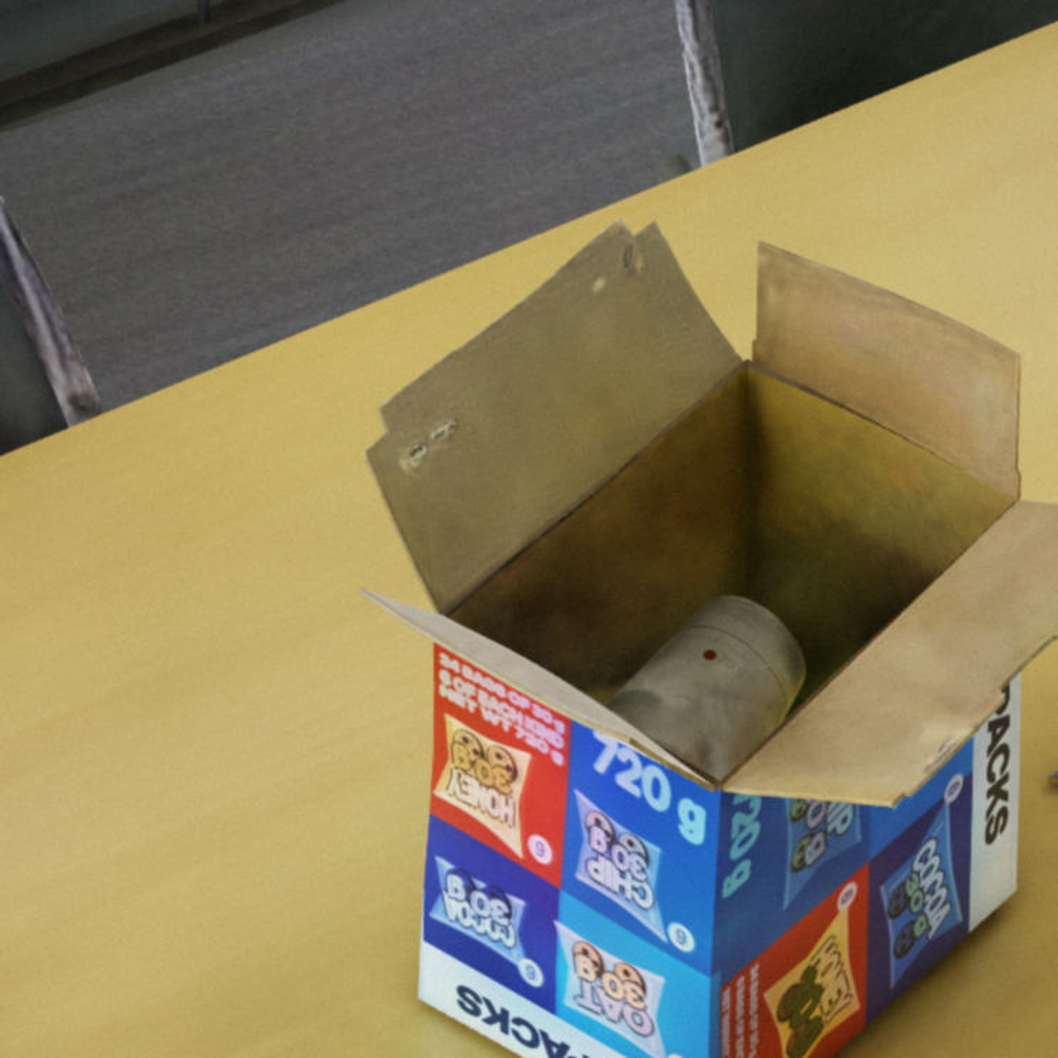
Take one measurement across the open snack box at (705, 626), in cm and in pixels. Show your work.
True span ≈ 38.2 cm
Edges: (524, 1057), (853, 277)
Apparent span = √((853 - 524)² + (1057 - 277)²) = 847 px
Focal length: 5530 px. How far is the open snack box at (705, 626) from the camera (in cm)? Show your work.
Distance = focal length · true span / apparent span = 5530 · 38.2 / 847 = 249.4 cm
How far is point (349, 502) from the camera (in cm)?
283.5
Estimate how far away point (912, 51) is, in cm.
326.2
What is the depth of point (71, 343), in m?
2.892
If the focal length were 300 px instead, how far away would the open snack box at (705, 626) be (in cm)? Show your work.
Distance = focal length · true span / apparent span = 300 · 38.2 / 847 = 13.5 cm
